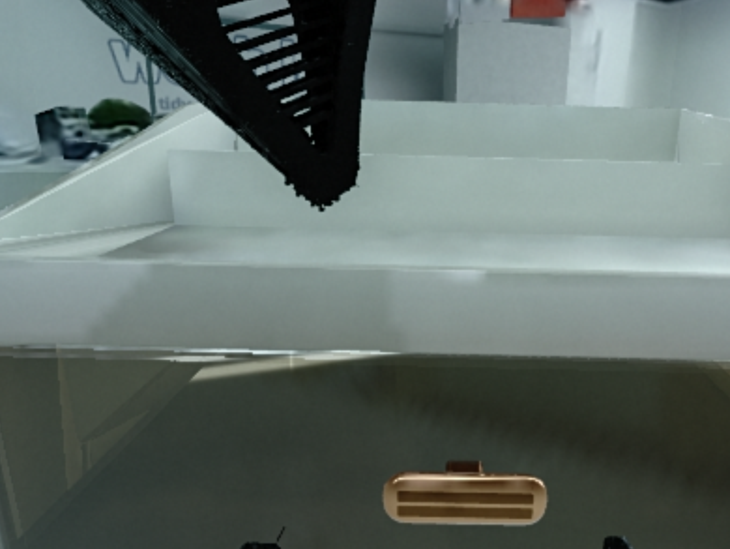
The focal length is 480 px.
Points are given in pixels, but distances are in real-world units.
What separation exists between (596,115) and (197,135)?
17.9 cm

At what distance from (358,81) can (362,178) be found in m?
0.045

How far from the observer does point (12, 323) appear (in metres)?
0.111

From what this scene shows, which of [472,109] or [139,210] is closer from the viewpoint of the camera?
[139,210]

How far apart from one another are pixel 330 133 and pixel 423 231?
5.6 cm

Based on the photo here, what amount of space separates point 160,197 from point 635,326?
16.4cm

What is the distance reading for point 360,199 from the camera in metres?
0.181

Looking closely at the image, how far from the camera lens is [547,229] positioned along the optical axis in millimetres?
171

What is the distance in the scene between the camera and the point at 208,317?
0.104m

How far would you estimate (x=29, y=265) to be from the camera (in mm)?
106

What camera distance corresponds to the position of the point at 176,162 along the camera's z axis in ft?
0.619

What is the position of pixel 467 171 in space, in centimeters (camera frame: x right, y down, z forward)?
(3.8, -3.9, 17.0)

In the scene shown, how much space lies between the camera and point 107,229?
16.2 centimetres

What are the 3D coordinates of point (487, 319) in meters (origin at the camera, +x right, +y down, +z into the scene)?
(0.025, 0.009, 0.093)

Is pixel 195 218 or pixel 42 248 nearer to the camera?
pixel 42 248

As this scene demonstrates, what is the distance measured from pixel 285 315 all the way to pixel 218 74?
0.058 metres

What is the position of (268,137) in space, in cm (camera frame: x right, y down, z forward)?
(-2.5, -3.7, 13.0)

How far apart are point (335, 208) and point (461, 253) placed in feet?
0.184

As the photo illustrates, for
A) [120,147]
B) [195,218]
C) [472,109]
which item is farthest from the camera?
[472,109]

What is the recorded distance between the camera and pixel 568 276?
0.088 metres

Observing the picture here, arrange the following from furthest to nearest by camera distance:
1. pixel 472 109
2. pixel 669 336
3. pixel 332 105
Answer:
pixel 472 109, pixel 332 105, pixel 669 336

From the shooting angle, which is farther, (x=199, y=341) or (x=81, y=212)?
(x=81, y=212)

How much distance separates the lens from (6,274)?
0.353 feet
